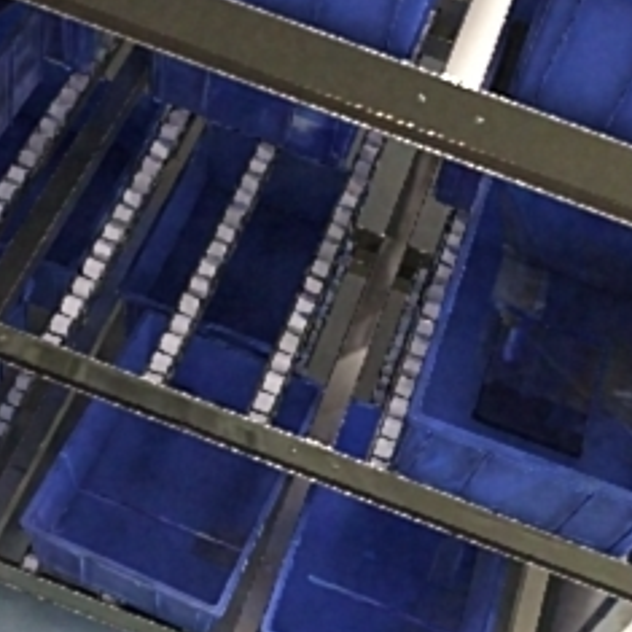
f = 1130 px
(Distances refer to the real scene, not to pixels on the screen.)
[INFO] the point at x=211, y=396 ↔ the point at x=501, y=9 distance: 3.9 feet
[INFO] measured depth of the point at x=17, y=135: 8.2 feet
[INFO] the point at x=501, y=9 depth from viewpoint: 4.0 feet
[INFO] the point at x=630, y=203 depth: 3.8 feet
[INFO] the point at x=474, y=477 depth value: 4.8 feet
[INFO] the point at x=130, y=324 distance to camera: 7.2 feet
